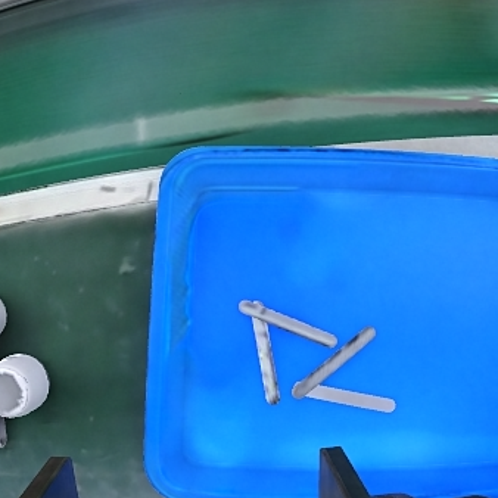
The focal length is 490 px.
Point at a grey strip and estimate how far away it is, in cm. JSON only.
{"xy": [355, 344], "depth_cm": 44.9}
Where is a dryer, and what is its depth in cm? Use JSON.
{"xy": [8, 380], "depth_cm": 41.9}
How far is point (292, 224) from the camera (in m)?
0.48
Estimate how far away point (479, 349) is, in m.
0.44
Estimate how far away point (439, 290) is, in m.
0.45
